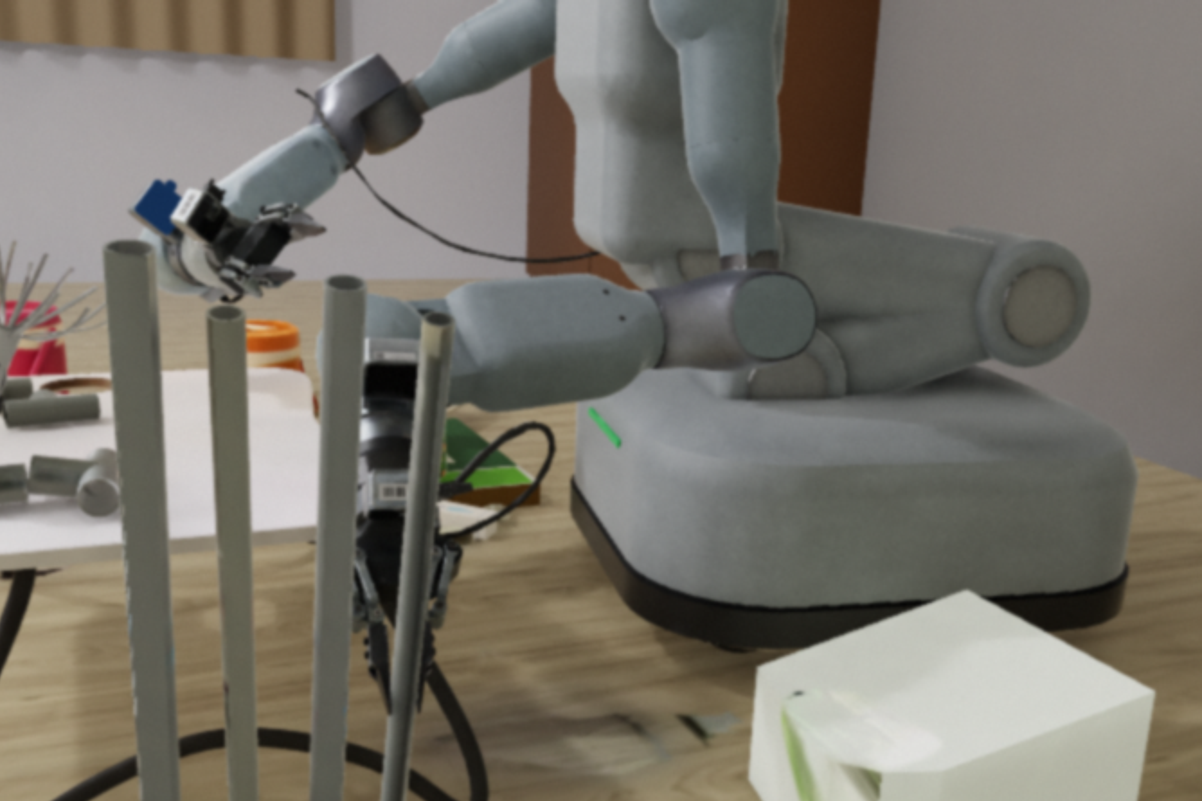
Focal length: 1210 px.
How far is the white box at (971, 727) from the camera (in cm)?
99.1
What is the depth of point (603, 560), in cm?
143.1
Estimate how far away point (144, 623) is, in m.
0.671
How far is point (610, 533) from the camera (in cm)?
141.0
